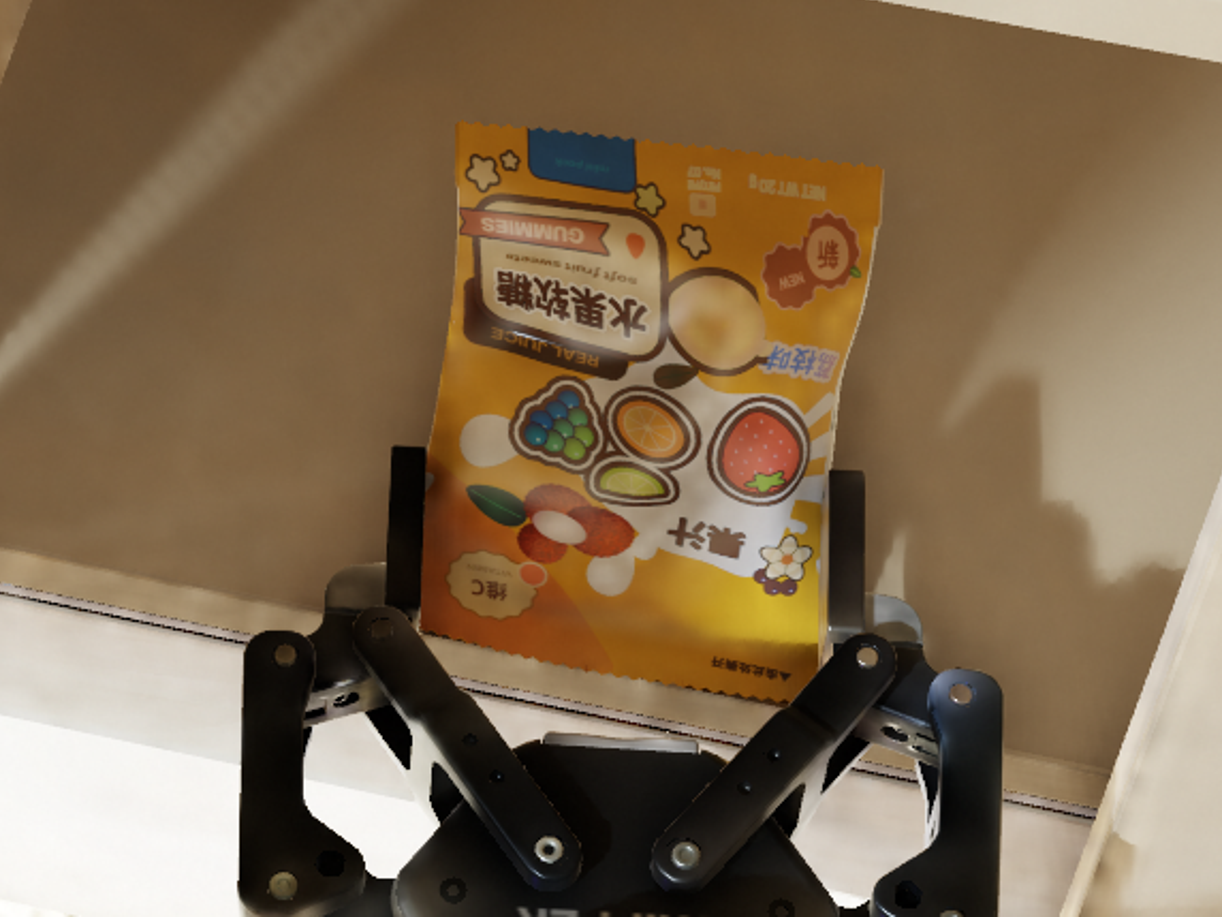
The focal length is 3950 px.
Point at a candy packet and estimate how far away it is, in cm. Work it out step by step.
Pixel: (571, 467)
Opposite edges: (610, 673), (672, 145)
Size in the image = sqrt((672 - 610)^2 + (673 - 145)^2) = 532 px
Physical size: about 10.7 cm
Distance = focal length * physical size / size in the image = 3950 * 10.7 / 532 = 79.4 cm
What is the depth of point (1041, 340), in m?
0.857
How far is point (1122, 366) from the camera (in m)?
0.853
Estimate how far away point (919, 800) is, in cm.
81.9
